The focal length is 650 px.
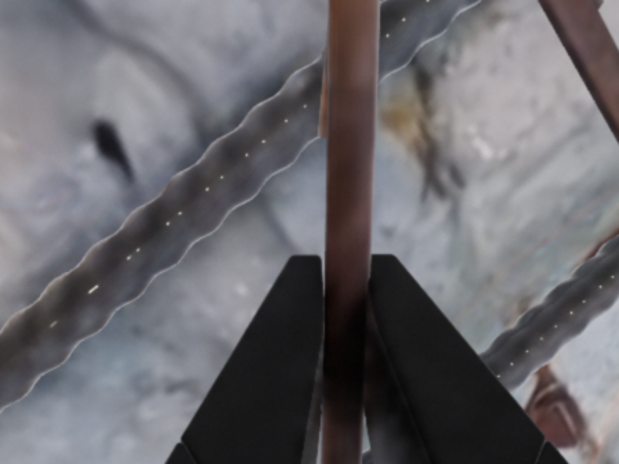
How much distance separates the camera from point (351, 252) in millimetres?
75

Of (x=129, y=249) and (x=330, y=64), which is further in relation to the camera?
(x=129, y=249)

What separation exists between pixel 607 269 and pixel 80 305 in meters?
0.111

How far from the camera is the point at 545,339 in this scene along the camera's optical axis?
14.3 cm

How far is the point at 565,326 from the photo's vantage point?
0.143 meters

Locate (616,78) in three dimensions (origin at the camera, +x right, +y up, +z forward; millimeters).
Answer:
(40, 20, 84)

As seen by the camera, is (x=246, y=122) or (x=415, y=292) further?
(x=246, y=122)

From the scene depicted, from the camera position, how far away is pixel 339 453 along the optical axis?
8.3 centimetres

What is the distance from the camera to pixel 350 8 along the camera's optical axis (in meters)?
0.068

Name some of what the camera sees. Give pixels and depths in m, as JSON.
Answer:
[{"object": "brown rebar", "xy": [518, 351], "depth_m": 0.142}]

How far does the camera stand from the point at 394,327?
0.069 metres

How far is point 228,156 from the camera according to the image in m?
0.106

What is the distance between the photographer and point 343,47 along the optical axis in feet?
0.227

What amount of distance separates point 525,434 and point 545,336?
3.67 inches

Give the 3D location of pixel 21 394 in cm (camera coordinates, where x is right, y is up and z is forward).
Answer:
(-4.8, -2.7, 10.6)
